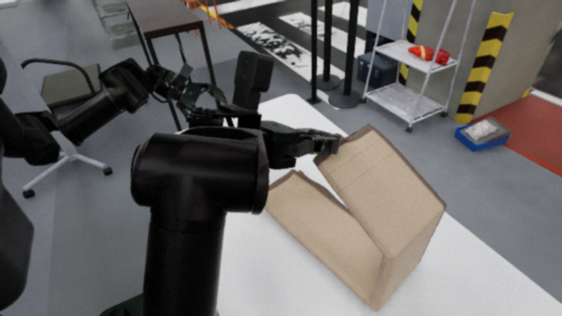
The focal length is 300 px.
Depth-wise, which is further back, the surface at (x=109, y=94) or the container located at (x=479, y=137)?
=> The farther one is the container located at (x=479, y=137).
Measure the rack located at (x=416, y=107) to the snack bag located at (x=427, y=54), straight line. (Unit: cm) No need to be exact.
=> Somewhere around 37cm.
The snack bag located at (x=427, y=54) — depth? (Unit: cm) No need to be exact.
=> 215cm, roughly.
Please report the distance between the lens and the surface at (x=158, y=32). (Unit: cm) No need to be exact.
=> Approximately 172cm.
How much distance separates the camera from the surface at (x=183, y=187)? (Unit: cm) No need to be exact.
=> Maybe 28cm.
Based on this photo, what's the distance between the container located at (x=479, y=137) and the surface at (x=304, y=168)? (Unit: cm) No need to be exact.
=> They're about 174cm apart.
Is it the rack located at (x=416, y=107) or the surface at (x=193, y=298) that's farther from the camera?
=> I'd go with the rack located at (x=416, y=107).
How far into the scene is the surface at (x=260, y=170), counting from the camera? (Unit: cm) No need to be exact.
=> It's about 29cm away.
